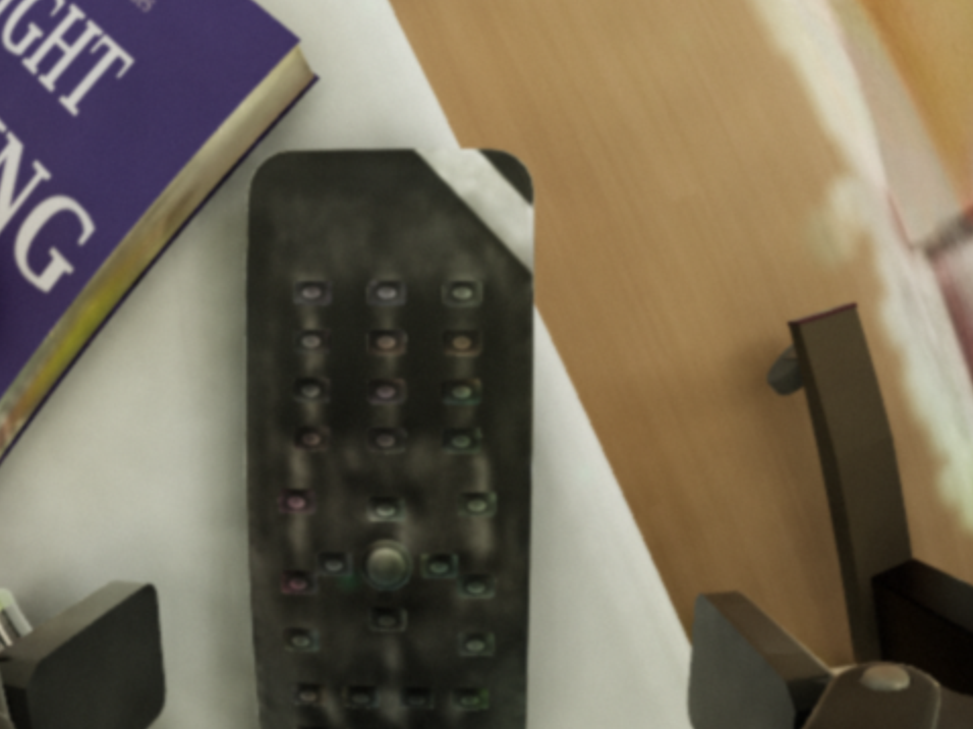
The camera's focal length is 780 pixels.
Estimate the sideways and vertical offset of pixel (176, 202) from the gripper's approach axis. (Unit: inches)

left by 2.1 / up by 3.0

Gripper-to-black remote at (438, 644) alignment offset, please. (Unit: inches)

right by 0.0 / down by 0.4

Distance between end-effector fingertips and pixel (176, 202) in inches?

3.9

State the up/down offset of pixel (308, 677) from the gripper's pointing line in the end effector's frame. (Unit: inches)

down by 0.7

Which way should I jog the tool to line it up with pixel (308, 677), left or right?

left

